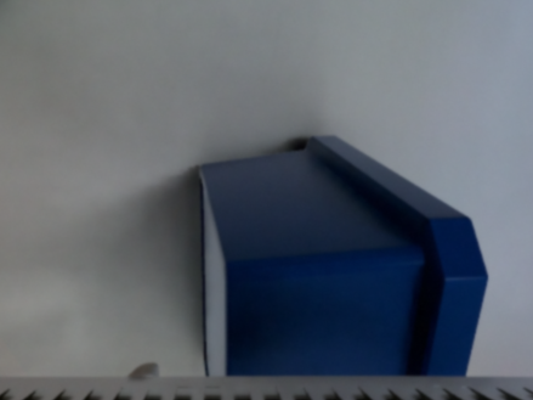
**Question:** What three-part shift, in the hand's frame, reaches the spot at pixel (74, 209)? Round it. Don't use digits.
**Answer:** five centimetres left; two centimetres up; six centimetres forward

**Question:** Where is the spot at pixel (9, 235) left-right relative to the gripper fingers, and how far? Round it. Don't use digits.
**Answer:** eight centimetres left

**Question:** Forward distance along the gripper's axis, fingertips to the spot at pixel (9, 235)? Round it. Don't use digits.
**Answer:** five centimetres

